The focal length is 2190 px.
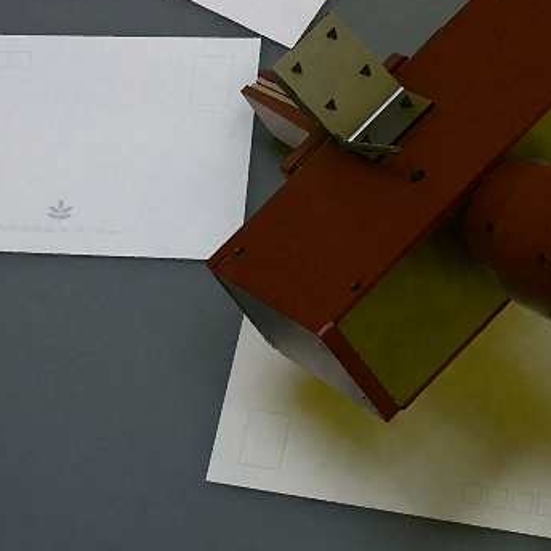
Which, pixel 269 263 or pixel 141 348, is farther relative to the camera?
pixel 141 348

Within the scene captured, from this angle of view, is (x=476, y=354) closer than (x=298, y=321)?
No

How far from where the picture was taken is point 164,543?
2.435ft

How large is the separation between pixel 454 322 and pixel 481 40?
0.319 feet

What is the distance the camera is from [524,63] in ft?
2.235

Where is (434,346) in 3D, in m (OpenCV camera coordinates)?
(0.048, 0.022, 0.666)

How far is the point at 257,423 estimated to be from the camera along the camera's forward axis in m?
0.757

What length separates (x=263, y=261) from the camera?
685 millimetres

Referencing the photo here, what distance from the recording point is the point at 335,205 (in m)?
0.684

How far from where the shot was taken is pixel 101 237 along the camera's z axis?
0.793 m

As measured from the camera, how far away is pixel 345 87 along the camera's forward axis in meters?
0.700

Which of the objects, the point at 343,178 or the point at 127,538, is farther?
the point at 127,538

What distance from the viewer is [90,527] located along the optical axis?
74.7 centimetres

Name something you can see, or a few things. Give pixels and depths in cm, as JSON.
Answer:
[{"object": "white postcard", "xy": [181, 159], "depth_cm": 80.5}]

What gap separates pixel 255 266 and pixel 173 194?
0.396ft

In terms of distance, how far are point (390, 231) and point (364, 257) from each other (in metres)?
0.011

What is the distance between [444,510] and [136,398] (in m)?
0.115

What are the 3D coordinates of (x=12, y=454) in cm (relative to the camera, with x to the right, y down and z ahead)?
(-9.2, 6.2, 76.1)
